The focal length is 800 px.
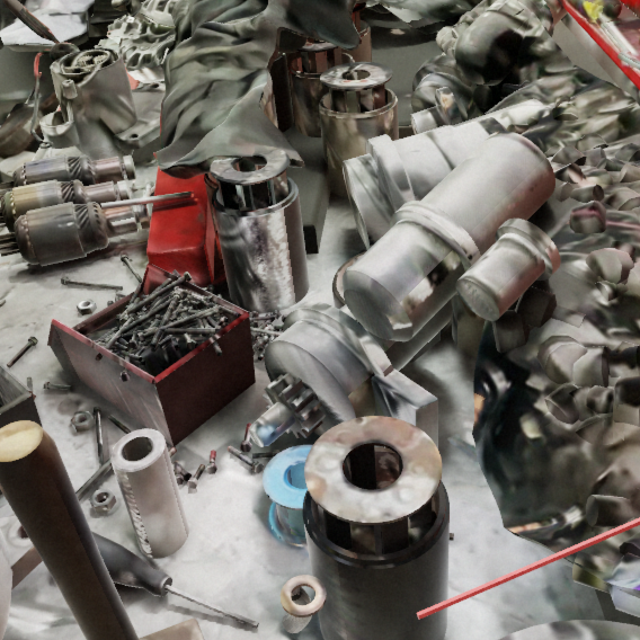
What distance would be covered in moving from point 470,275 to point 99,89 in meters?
0.611

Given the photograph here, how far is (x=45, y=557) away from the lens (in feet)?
1.153

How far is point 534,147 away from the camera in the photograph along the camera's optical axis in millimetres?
548

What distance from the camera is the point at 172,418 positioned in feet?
1.923

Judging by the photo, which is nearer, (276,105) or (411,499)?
(411,499)

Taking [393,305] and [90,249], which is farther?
[90,249]

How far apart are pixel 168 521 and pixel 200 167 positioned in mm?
320

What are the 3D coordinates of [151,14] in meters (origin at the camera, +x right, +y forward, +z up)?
(-0.231, 1.095, 0.420)

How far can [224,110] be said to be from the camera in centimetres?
74.8

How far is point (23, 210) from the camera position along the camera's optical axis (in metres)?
0.833

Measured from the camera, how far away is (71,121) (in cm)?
94.8

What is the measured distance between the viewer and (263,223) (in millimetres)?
668

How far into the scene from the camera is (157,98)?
103.9 centimetres

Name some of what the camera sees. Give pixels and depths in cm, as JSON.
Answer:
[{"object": "black starter motor", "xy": [399, 513], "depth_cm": 37.1}, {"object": "grey metal bushing", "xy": [154, 469], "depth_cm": 47.9}, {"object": "grey starter housing", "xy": [430, 258], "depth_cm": 51.0}, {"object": "black handled screwdriver", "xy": [129, 565], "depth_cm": 49.6}, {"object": "grey green cloth rag", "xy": [197, 76], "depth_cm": 77.0}]

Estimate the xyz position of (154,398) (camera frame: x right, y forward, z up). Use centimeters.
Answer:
(-11.8, 57.1, -5.6)

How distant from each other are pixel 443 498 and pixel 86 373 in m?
0.353

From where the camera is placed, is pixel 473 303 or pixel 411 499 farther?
pixel 473 303

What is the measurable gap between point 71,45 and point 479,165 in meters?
0.644
